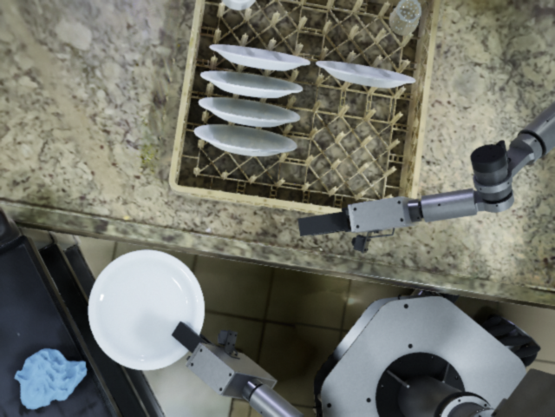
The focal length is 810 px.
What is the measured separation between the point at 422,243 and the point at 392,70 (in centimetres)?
37.8

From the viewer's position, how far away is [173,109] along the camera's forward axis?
170.2 cm

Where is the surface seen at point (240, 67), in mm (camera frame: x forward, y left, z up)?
(1641, 75, 286)

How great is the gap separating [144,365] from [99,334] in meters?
0.10

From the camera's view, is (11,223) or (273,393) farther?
(11,223)

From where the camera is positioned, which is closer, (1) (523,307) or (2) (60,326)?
(2) (60,326)

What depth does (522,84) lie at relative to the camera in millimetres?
1775

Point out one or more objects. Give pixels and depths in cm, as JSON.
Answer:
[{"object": "beige dish rack", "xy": [411, 175], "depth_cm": 167.2}, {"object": "white plate", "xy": [143, 289], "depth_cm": 140.9}, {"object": "clear glass", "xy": [408, 20], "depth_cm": 165.7}, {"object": "blue cloth", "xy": [55, 370], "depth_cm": 155.4}]

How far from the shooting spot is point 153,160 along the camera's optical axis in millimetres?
1690

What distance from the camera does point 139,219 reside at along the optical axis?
1.68 meters

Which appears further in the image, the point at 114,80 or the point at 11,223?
the point at 114,80

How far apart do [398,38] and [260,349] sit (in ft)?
3.76

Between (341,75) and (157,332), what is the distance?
0.60 meters

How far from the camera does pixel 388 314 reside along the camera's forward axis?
2234 millimetres

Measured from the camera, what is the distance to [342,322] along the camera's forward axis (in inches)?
100.00

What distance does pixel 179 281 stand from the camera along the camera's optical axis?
139.8 centimetres

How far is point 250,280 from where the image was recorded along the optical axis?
252.7 cm

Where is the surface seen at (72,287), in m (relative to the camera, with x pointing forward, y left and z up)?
(1.963, 0.498, -0.193)
